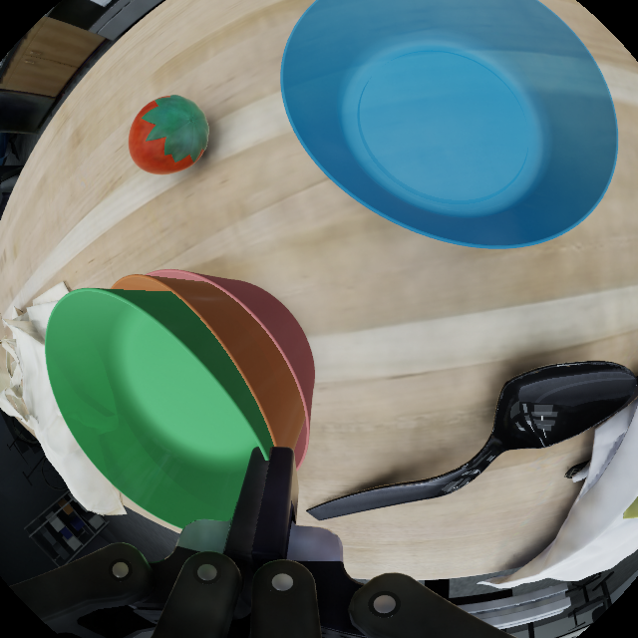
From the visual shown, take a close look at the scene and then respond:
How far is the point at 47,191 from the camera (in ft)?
0.627

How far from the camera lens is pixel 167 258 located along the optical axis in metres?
0.158

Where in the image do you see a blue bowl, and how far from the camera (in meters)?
(408, 123), 0.098 meters

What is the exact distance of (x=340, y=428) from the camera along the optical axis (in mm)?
156

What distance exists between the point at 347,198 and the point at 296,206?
0.98 inches

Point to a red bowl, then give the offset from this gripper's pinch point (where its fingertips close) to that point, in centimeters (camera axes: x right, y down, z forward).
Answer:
[255, 300], offset (-1.1, -5.6, 2.9)

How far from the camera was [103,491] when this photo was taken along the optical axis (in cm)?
25.4

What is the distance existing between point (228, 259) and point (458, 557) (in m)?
0.302

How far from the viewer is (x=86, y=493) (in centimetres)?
23.3

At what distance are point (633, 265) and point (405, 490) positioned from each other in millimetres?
187

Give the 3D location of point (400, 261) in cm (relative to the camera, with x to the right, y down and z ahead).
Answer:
(3.7, -2.6, 12.2)

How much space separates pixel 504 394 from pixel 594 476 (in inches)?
4.30

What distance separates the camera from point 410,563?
0.183m

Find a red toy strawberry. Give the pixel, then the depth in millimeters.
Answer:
(162,145), 99 millimeters

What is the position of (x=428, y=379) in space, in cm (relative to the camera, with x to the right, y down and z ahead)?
(5.5, 3.1, 13.3)

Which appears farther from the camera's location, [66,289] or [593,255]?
[66,289]

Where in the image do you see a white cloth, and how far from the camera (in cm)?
(611,440), 9.2 cm

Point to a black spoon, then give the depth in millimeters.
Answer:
(536, 414), 117 millimeters

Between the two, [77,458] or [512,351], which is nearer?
[512,351]

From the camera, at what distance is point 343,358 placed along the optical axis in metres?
0.143

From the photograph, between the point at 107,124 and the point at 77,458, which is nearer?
the point at 107,124

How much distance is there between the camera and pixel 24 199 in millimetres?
217
